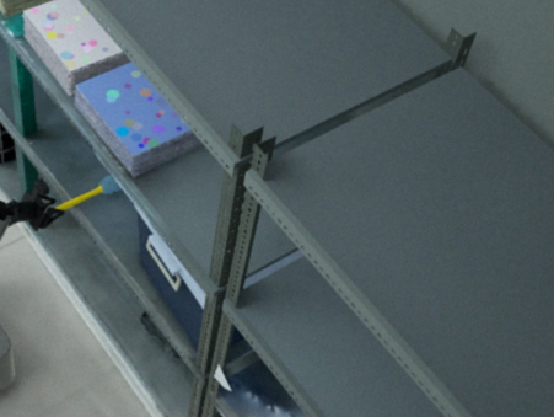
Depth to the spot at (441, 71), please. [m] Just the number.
2.40
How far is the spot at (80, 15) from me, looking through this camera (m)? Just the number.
2.81
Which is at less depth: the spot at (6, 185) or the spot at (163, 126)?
spot at (163, 126)
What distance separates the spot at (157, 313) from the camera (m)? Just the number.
2.88
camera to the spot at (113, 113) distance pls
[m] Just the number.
2.63
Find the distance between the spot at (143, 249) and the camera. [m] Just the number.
2.88
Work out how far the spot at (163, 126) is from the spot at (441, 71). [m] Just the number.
0.71
